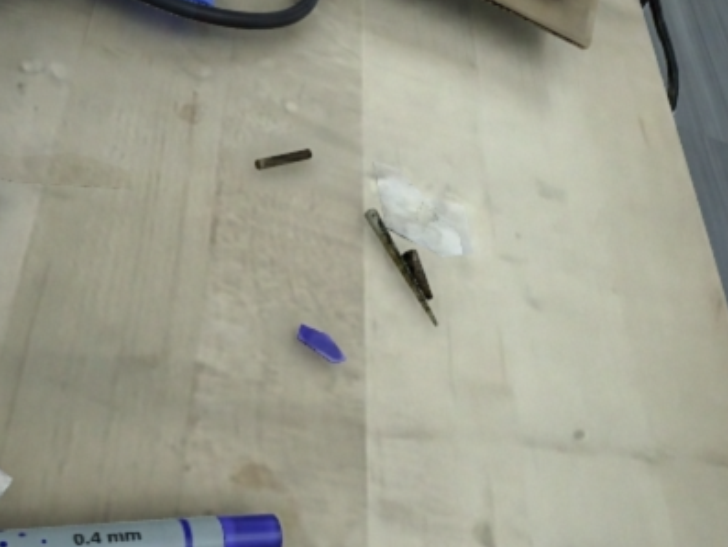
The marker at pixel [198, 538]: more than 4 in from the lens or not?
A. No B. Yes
B. Yes

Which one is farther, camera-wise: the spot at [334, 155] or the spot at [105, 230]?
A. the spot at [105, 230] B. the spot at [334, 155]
B. the spot at [334, 155]

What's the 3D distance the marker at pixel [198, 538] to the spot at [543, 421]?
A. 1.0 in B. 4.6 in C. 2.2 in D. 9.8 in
B. 4.6 in

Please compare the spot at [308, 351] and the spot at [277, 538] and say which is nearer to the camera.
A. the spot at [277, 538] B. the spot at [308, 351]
A. the spot at [277, 538]

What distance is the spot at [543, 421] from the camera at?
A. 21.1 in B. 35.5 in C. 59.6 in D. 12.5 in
D. 12.5 in

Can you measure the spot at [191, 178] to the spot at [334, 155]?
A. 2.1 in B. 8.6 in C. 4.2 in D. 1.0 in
A. 2.1 in

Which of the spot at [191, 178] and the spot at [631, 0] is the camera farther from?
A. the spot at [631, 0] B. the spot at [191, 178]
A. the spot at [631, 0]

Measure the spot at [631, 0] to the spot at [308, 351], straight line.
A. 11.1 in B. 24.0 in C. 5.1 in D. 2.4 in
A. 11.1 in

